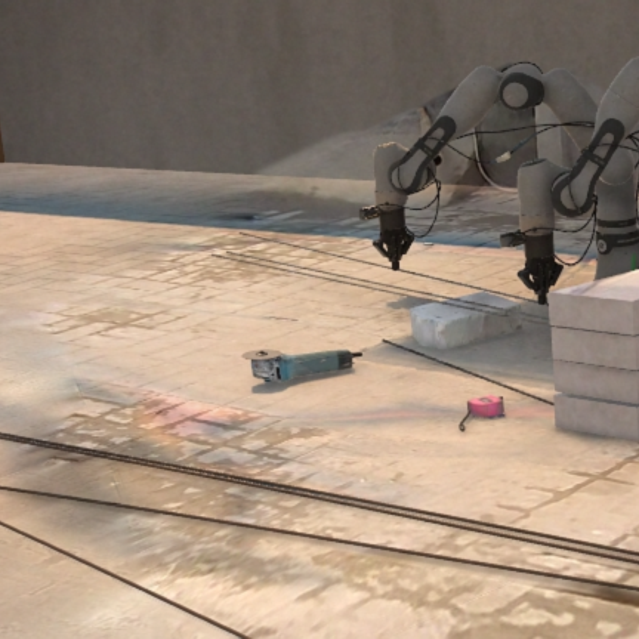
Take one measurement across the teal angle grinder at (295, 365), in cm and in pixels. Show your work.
Actual size ≈ 25.3 cm
Opposite edges: (251, 365), (352, 365)
Size in pixels = 352 − 251 = 101 px
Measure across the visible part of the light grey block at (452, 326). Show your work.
Actual size ≈ 28.8 cm
Opposite edges: (411, 326), (521, 326)
Size in pixels = 521 − 411 = 110 px
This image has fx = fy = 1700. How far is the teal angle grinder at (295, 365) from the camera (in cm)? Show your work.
Depth = focal length × actual size ÷ size in pixels = 1700 × 25.3 ÷ 101 = 425.8 cm
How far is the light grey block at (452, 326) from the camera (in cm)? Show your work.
Depth = focal length × actual size ÷ size in pixels = 1700 × 28.8 ÷ 110 = 445.1 cm
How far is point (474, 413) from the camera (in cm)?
376.3
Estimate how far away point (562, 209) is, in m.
4.113
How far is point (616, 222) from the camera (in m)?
4.653
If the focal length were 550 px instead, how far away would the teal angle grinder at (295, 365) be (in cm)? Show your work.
Depth = focal length × actual size ÷ size in pixels = 550 × 25.3 ÷ 101 = 137.8 cm
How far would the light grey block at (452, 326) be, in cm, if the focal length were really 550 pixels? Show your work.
Depth = focal length × actual size ÷ size in pixels = 550 × 28.8 ÷ 110 = 144.0 cm
